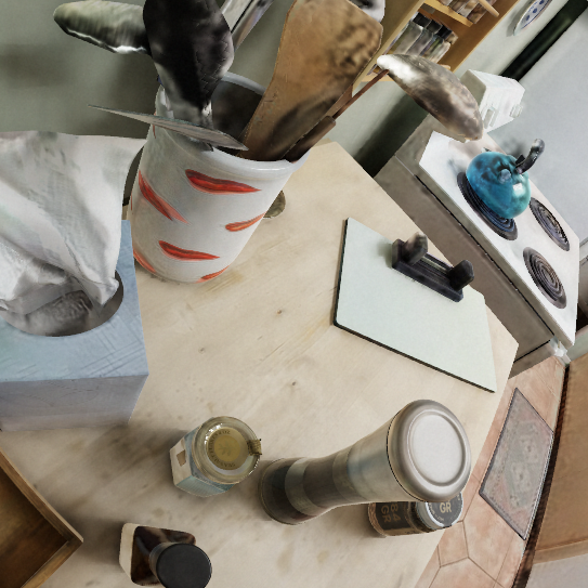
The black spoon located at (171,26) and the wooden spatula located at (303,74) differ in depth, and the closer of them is the black spoon.
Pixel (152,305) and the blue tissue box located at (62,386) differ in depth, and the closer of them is the blue tissue box located at (62,386).
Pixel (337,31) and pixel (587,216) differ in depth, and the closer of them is pixel (337,31).
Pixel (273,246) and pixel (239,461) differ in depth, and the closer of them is pixel (239,461).
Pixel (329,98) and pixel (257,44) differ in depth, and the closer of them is pixel (329,98).
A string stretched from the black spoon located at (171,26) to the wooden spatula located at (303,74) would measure 113 mm.
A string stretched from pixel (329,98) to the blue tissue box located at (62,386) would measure 271 mm.
